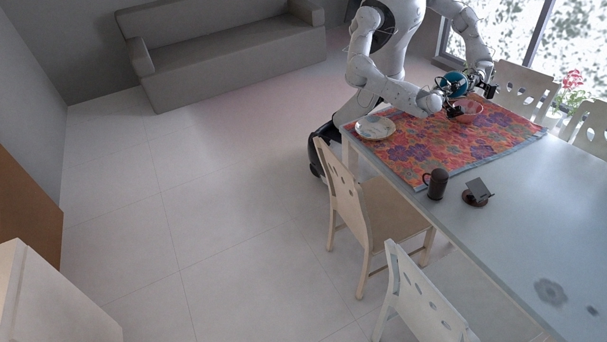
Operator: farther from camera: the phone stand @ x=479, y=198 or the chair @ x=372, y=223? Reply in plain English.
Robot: Of the phone stand @ x=479, y=198 and the chair @ x=372, y=223, the more remote from the camera is the chair.
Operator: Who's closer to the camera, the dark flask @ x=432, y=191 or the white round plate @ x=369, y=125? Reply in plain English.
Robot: The dark flask @ x=432, y=191 and the white round plate @ x=369, y=125 differ in depth, and the closer of them is the dark flask.
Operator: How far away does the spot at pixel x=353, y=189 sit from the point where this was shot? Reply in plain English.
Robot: In this image, the depth of the spot at pixel x=353, y=189 is roughly 133cm.
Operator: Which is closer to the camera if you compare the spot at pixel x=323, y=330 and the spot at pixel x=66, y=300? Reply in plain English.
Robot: Of the spot at pixel x=66, y=300 and the spot at pixel x=323, y=330, the one nearer the lens is the spot at pixel x=66, y=300.
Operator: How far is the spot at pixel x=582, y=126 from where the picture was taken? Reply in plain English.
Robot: The scene depth at the spot at pixel x=582, y=126 is 153cm.
